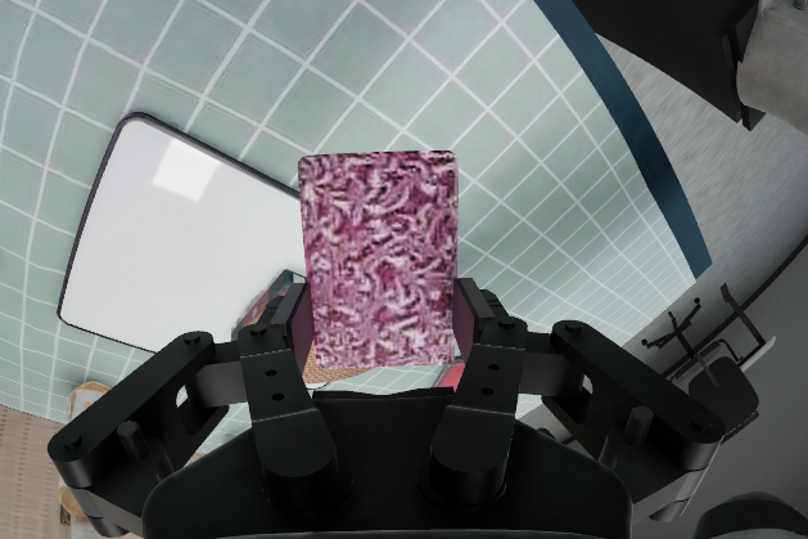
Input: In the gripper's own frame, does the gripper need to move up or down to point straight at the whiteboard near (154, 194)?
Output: The gripper should go up.
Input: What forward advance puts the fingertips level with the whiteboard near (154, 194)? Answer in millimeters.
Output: That'd be 94 millimeters.
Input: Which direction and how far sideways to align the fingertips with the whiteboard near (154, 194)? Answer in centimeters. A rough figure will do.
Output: Estimate: 14 centimeters left.
